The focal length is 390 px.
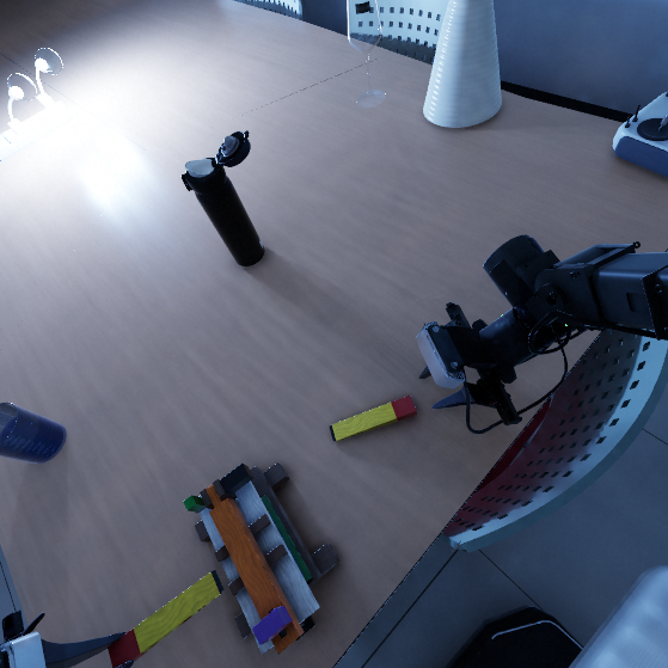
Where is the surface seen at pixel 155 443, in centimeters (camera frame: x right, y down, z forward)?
(-29.2, 18.1, 62.9)

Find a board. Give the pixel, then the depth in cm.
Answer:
(283, 575), 43.0 cm

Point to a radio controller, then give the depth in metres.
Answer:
[654, 142], 0.681 metres

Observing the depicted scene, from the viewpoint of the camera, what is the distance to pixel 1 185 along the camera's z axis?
1.165 m

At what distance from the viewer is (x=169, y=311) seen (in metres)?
0.771

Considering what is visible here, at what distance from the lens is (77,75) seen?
1471 mm

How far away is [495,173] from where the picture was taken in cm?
78.3

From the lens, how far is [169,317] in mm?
763

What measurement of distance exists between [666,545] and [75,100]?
2271 mm

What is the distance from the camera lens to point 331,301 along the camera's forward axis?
0.704 meters

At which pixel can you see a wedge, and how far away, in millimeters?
(341,430), 574 millimeters

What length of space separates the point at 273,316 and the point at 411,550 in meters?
0.436

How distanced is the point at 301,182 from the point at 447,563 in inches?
43.02

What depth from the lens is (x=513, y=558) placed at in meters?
1.070

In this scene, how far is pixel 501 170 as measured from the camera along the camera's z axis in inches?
30.88

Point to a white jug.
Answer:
(458, 93)

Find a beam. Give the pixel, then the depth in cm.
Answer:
[238, 533], 43.3 cm

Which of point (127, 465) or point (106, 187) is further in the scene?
point (106, 187)

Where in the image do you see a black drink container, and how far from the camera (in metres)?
(237, 226), 0.704 metres

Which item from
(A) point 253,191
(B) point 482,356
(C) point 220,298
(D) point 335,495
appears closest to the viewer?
(B) point 482,356

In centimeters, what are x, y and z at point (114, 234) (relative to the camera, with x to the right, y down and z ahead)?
(-53.0, -23.8, 93.3)

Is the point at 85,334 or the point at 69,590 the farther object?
the point at 85,334

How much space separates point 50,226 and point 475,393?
1.112 m
